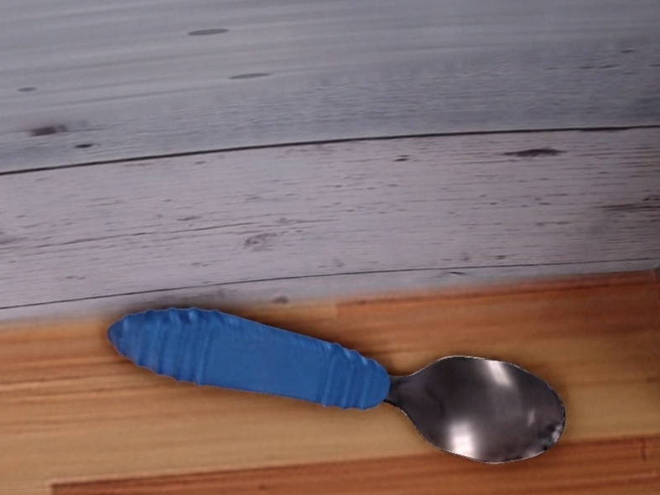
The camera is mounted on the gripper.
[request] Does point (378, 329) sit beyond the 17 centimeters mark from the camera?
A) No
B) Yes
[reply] B
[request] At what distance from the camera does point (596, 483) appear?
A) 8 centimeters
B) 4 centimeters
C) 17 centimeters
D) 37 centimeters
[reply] D
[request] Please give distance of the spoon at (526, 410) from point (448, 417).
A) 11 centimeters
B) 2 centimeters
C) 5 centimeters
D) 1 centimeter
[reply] B
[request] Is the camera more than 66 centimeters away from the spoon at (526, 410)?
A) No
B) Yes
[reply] A
